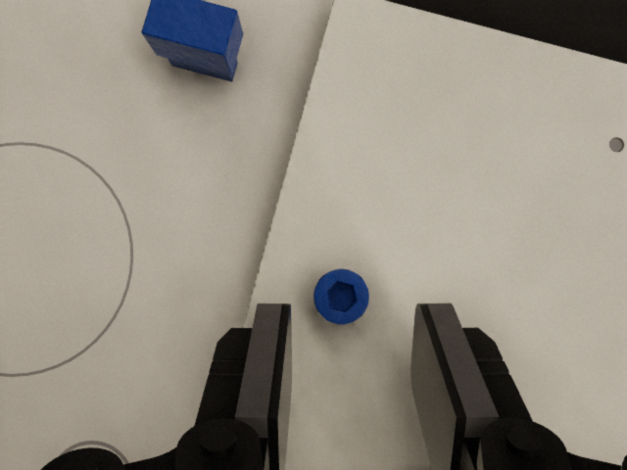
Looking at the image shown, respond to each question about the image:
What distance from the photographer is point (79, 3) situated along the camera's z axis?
17.9cm

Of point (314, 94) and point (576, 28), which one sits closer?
point (314, 94)

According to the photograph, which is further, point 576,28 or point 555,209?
point 576,28

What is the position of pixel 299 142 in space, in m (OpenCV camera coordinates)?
(-0.004, -0.023, 0.162)

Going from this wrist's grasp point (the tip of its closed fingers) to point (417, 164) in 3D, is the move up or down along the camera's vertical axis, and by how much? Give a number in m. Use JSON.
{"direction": "up", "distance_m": 0.043}

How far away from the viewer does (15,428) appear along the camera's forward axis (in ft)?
0.557

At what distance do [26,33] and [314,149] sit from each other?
0.285ft

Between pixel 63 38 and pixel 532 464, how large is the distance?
157mm

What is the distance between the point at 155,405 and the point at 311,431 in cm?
4.3

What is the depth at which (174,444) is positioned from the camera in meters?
0.170

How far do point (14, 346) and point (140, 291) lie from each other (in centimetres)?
3.6

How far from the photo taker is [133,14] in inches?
7.04

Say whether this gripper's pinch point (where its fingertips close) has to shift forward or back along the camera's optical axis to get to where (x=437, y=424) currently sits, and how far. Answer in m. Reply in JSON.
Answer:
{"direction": "back", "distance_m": 0.018}

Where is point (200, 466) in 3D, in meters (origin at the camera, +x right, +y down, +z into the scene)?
(-0.016, 0.032, 0.090)

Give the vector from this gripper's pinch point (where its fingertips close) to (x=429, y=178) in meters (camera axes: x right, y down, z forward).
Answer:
(0.020, -0.039, 0.029)

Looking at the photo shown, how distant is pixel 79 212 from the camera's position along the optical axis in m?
0.174

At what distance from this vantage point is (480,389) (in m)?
0.107

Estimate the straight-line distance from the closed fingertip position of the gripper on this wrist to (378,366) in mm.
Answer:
27

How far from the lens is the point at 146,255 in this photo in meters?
0.174

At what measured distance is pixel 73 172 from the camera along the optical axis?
0.175 metres

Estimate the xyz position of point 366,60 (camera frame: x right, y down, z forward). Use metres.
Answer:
(0.013, -0.044, 0.164)

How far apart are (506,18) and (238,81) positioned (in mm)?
78

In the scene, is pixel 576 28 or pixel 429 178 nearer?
pixel 429 178

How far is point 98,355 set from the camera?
0.171m

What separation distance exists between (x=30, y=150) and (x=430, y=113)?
0.106 m
